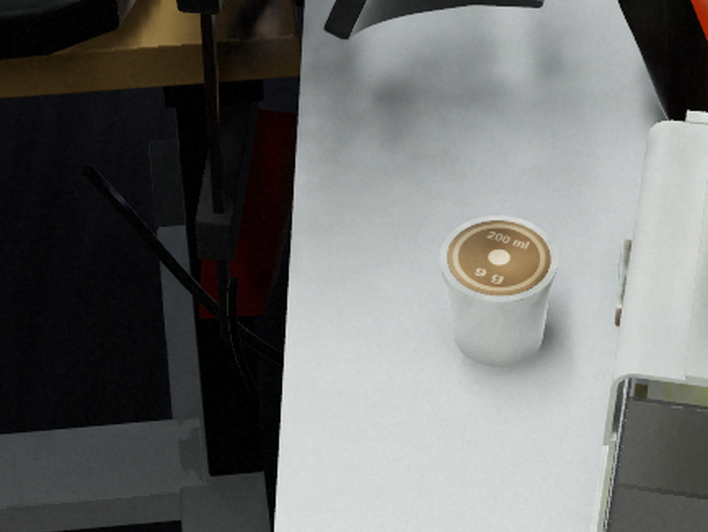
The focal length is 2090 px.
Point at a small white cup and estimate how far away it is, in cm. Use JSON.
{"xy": [516, 261], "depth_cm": 79.6}
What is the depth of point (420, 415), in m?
0.810
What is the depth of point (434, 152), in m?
0.900
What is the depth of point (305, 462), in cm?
79.7
